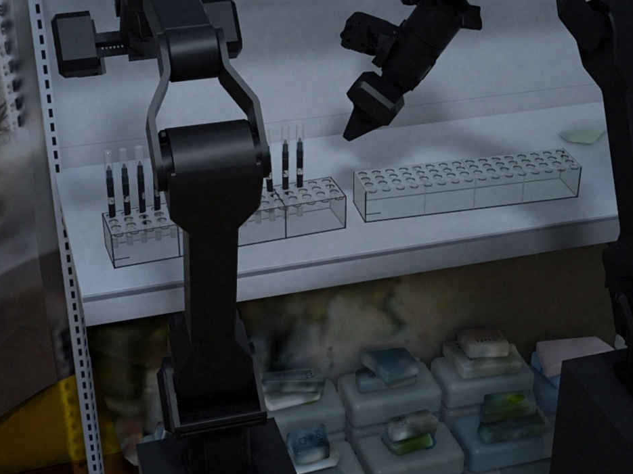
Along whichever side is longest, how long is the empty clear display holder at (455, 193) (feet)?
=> Around 1.0 feet
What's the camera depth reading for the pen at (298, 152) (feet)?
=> Around 4.8 feet
